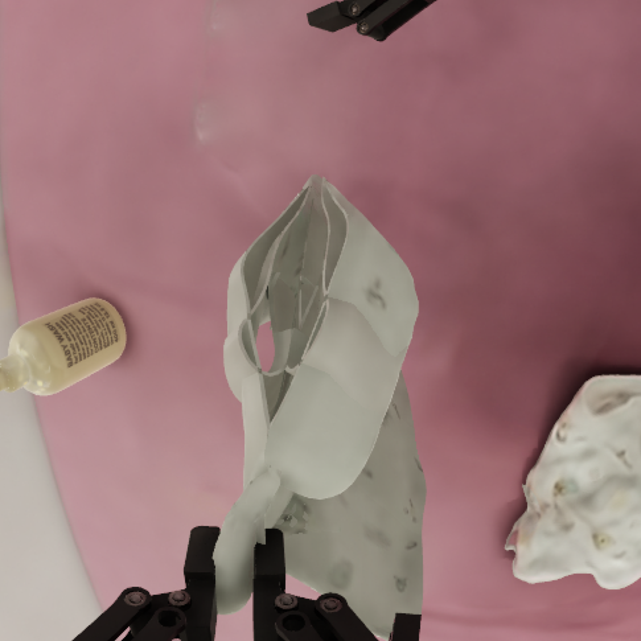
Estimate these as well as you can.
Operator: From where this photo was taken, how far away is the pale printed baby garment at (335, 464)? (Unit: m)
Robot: 0.132
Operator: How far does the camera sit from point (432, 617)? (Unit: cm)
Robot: 46.8
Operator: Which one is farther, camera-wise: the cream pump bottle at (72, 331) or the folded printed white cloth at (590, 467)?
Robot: cream pump bottle
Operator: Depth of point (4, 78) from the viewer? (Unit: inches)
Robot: 17.3
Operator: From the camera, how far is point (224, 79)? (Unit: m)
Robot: 0.357
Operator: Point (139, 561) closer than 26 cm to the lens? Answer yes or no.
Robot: no
